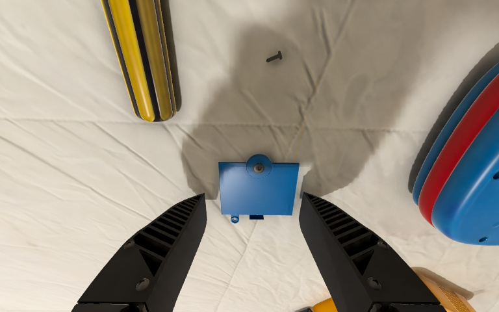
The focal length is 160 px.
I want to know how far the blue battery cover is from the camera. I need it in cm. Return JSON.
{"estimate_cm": 11.8}
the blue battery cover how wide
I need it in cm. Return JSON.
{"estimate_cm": 5.6}
